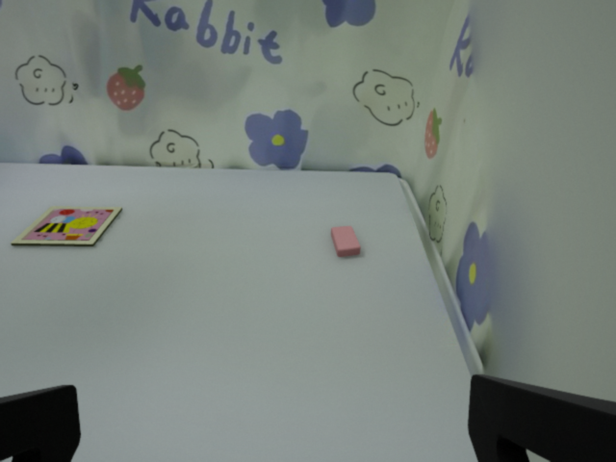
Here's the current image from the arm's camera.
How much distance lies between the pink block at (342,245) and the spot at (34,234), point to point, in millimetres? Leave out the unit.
418
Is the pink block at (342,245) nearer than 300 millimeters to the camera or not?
no
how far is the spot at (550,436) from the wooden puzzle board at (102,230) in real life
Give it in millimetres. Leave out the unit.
636
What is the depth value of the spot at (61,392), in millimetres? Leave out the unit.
94
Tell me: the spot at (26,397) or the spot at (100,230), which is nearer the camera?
spot at (26,397)
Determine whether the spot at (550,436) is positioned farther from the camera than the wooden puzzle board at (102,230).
no
